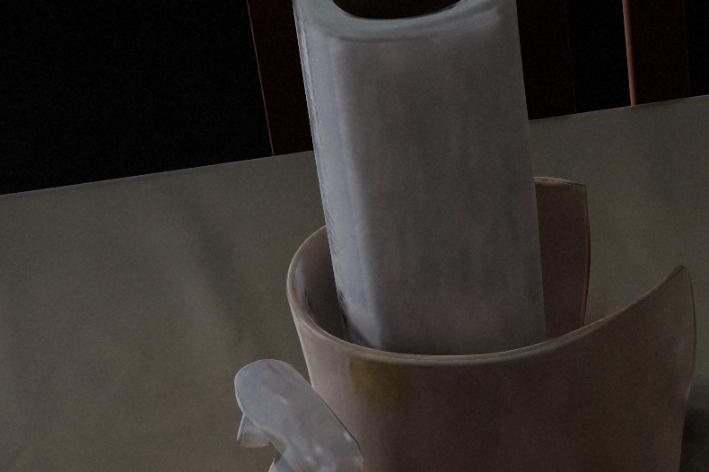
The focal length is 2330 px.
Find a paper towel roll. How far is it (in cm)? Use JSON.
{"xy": [460, 160], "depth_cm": 73.7}
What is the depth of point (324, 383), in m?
0.778
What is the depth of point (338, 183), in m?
0.757
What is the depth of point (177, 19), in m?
1.860
